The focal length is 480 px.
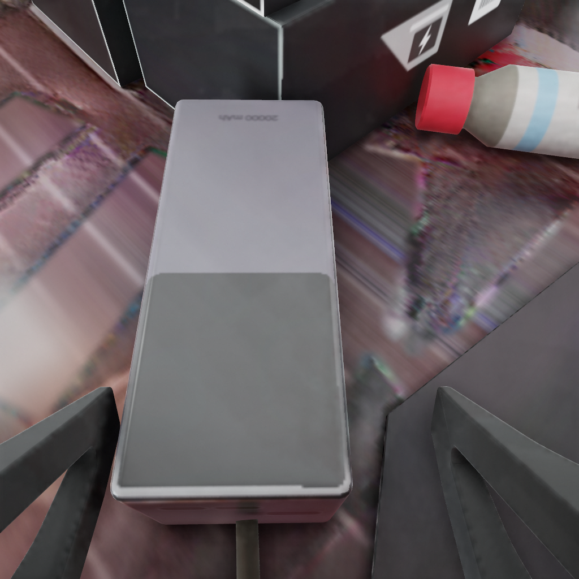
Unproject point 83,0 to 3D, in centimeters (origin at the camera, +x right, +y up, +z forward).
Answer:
(-9.3, 13.1, 21.6)

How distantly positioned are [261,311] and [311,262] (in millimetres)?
20

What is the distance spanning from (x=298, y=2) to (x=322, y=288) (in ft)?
0.312

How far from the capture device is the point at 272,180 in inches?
5.67

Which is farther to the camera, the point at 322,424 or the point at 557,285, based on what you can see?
the point at 557,285

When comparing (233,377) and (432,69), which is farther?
(432,69)

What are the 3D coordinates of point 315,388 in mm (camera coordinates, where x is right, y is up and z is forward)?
(6, -23, 110)

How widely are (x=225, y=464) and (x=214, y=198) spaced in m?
0.075

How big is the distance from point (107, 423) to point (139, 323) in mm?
25

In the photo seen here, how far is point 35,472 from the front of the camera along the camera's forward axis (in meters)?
0.084

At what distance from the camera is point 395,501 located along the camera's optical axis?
0.141 metres

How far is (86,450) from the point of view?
4.06 inches

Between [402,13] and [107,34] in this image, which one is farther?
[107,34]

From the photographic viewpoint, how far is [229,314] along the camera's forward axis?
119mm

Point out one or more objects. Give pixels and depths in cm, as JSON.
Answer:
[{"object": "grey power bank", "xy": [273, 411], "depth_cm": 10.7}, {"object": "small bottle", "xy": [536, 120], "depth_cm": 20.0}]

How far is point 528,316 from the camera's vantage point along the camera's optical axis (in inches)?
6.90

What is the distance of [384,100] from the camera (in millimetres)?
219

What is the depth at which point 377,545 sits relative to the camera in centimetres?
13.5
